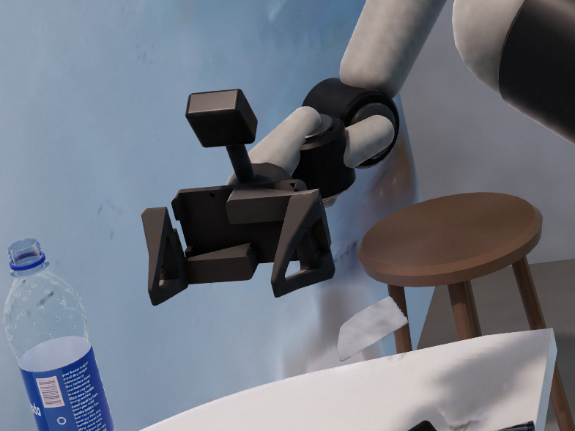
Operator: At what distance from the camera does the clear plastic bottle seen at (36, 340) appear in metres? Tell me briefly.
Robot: About 1.60 meters from the camera.
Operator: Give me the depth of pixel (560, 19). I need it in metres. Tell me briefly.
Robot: Close to 0.98 meters.
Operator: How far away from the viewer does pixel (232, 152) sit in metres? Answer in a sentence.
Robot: Its depth is about 1.48 meters.
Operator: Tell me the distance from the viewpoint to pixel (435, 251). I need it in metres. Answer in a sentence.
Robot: The depth is 2.89 meters.
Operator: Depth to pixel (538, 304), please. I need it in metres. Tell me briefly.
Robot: Maybe 2.99 meters.
